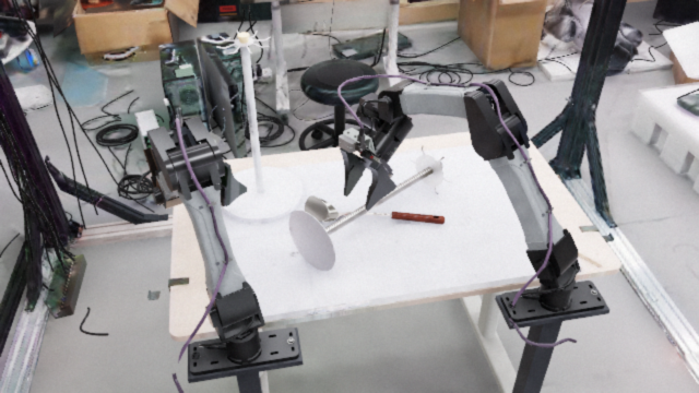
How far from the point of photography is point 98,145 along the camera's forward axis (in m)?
2.891

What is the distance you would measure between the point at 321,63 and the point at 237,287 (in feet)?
5.276

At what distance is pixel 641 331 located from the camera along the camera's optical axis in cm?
205.3

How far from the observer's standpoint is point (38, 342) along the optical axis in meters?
2.003

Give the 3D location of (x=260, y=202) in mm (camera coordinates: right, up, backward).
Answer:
(-217, -15, -1543)

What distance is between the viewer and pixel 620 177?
268.0 cm

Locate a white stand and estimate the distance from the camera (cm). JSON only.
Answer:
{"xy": [271, 200], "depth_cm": 154.9}

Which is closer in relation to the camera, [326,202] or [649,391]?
[326,202]

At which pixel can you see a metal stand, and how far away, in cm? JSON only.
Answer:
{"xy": [306, 229], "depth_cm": 133.6}

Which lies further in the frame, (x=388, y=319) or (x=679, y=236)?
(x=679, y=236)

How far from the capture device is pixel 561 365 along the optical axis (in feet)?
6.414

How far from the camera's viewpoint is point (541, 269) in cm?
116.6

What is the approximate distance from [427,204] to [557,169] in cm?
126.7

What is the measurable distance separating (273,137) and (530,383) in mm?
1796

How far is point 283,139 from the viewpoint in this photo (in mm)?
2920

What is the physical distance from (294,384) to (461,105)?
1106 millimetres

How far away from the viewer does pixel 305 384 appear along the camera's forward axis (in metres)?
1.908

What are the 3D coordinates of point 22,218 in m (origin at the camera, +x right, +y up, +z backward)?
(-1.296, -0.089, -2.503)

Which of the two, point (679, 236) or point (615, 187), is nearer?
point (679, 236)
